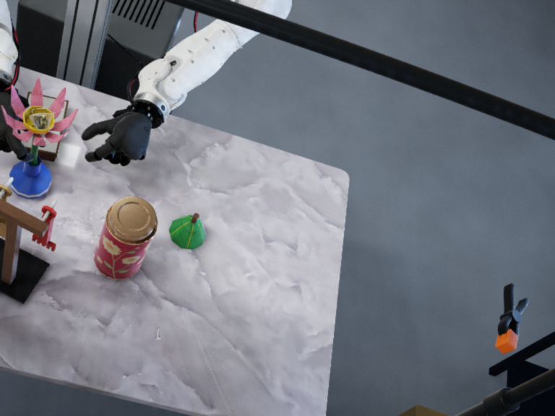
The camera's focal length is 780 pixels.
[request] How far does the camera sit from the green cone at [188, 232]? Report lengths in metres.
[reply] 1.72
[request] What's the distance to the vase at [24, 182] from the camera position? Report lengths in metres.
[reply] 1.64
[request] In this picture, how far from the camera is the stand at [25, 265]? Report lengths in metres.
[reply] 1.59
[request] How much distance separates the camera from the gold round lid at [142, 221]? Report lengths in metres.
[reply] 1.52
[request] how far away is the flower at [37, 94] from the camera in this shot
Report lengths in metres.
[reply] 1.52
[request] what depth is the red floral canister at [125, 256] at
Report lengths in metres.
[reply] 1.56
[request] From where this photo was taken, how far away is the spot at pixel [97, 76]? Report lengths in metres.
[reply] 2.20
